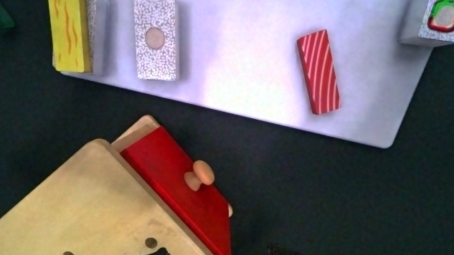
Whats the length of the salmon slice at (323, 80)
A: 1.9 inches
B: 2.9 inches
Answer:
B
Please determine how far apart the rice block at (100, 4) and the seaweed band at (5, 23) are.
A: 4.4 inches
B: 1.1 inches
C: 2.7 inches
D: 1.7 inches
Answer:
A
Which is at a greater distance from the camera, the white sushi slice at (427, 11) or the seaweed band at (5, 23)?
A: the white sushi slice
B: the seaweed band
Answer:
B
